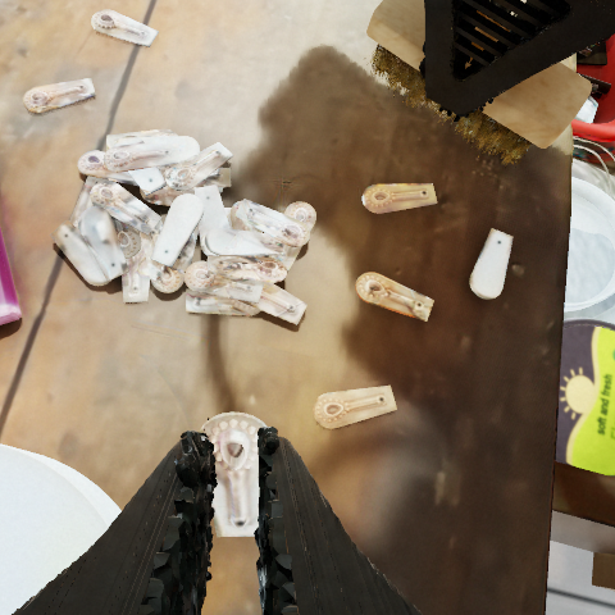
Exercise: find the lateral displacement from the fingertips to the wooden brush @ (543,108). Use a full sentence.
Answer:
I need to move sideways to line up with the wooden brush @ (543,108), and the move is 0.097 meters to the right.
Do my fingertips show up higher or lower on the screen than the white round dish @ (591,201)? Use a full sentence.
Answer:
The fingertips are lower in the shot.
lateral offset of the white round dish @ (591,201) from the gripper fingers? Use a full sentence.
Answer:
The horizontal offset in the image from the tool tip to the white round dish @ (591,201) is 0.222 meters to the right.
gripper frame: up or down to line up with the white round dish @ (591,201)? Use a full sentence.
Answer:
For pointing at the white round dish @ (591,201), the required vertical shift in the gripper frame is down.
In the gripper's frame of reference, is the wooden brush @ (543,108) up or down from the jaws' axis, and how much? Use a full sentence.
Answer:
In the end effector's frame, the vertical correction needed to align with the wooden brush @ (543,108) is 0.028 meters up.
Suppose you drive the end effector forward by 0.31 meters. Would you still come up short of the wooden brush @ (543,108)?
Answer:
No.
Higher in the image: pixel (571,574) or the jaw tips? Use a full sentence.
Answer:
In the image, the jaw tips appear higher than pixel (571,574).
